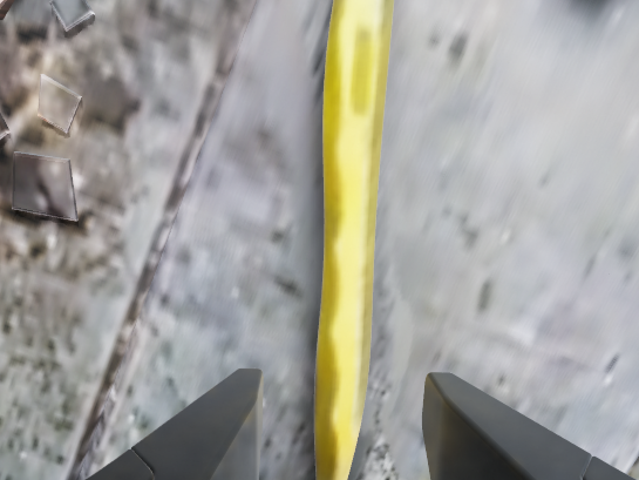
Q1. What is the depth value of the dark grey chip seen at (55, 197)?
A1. The dark grey chip seen at (55, 197) sits about 0.141 meters away.

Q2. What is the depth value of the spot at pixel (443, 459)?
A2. The spot at pixel (443, 459) sits about 0.093 meters away.

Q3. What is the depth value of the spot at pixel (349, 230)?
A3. The spot at pixel (349, 230) sits about 0.134 meters away.

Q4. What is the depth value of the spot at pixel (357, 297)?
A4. The spot at pixel (357, 297) sits about 0.138 meters away.

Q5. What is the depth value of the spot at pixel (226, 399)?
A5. The spot at pixel (226, 399) sits about 0.089 meters away.

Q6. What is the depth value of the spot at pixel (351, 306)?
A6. The spot at pixel (351, 306) sits about 0.139 meters away.

